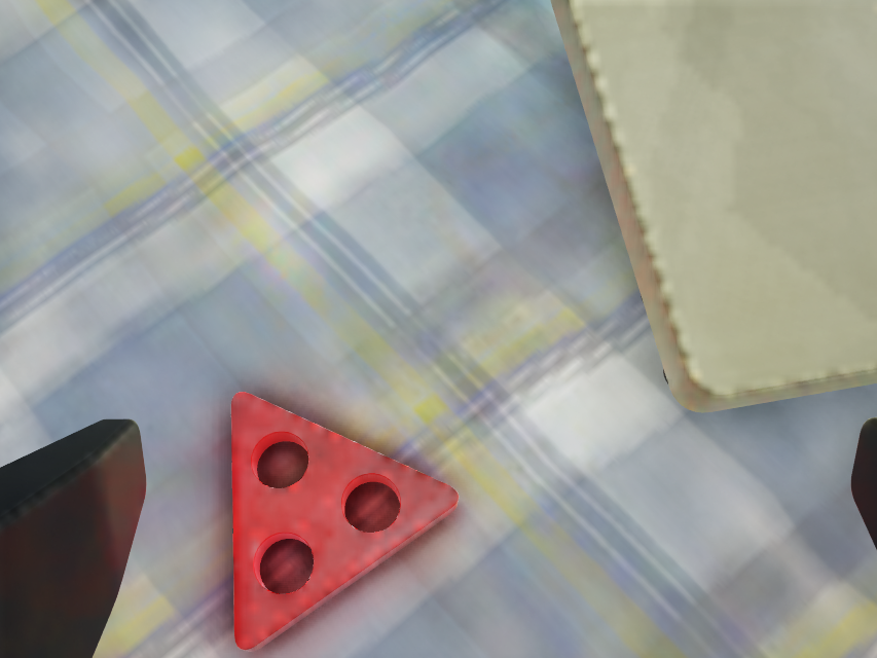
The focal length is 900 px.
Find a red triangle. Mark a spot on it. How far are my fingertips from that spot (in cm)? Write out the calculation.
Where the fingertips would meet: at (493, 459), depth ≈ 11.1 cm
Red triangle: at (327, 528), depth ≈ 18.6 cm
Ahead = object depth - fingertip depth = 18.6 - 11.1 = 7.5 cm
Right of the fingertips ≈ -2.5 cm
Down from the fingertips ≈ 2.5 cm
Total distance = √(ahead² + right² + down²) = √(7.5² + (-2.5)² + 2.5²) = 8.3 cm
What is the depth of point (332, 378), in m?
0.205
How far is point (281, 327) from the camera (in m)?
0.211
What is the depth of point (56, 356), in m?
0.211
